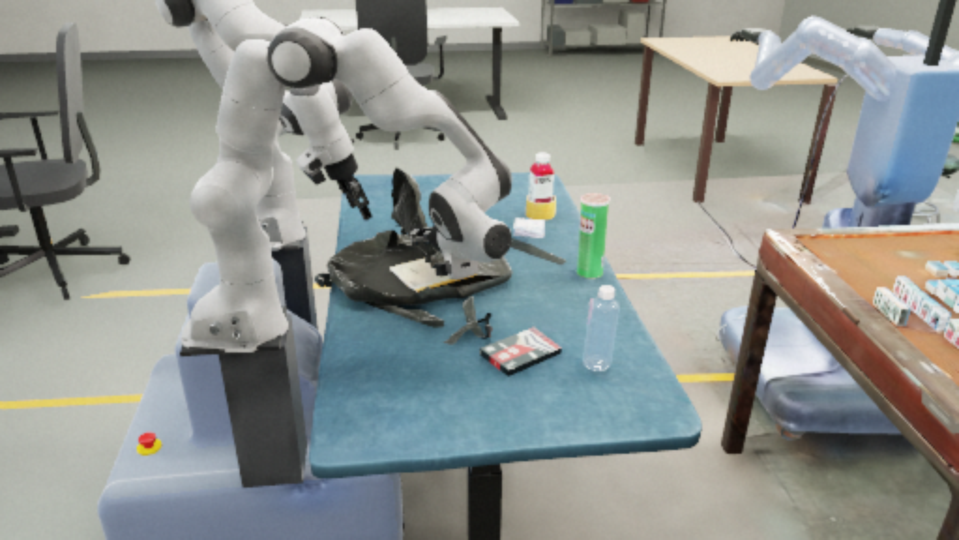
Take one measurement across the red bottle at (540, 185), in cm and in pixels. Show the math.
Actual span ≈ 11.4 cm
Endpoints: (540, 202), (542, 163)
Span in the image = √((542 − 540)² + (202 − 163)²) = 39 px
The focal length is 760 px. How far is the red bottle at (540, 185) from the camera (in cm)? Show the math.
Distance = focal length × actual span ÷ span in the image = 760 × 11.4 ÷ 39 = 222.2 cm
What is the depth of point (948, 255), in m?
2.036
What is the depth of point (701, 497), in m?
2.303
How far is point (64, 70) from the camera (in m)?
3.035
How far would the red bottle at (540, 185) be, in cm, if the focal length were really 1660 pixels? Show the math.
Distance = focal length × actual span ÷ span in the image = 1660 × 11.4 ÷ 39 = 485.2 cm
